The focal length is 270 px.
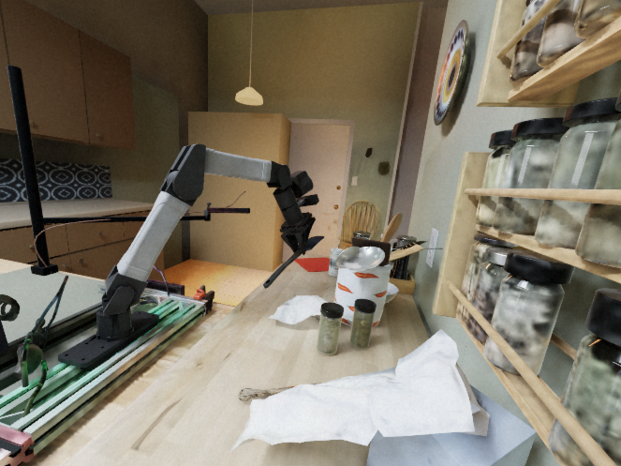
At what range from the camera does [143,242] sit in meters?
0.552

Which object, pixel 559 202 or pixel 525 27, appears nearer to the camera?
pixel 559 202

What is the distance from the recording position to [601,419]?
0.503 ft

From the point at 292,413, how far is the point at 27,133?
118.2 cm

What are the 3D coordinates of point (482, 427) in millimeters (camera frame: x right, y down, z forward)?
(175, 201, 275)

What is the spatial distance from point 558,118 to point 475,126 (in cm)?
43.2

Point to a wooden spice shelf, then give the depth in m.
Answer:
[595,54], 0.230 m

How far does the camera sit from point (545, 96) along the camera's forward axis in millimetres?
321

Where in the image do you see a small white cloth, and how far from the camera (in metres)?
(299,312), 0.683 metres

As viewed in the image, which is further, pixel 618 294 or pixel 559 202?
pixel 559 202

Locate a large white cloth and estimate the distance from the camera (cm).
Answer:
[434,378], 28.1 cm

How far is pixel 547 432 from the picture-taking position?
0.196 metres

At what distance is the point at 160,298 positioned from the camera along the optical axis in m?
0.790

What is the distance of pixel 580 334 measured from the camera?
0.269m

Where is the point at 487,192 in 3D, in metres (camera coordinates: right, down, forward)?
(0.187, -0.041, 0.298)

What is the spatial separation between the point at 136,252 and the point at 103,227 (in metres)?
1.793

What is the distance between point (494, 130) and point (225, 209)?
1.044 metres

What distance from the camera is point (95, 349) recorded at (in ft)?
1.664

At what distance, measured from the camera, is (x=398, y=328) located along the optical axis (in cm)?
72.4
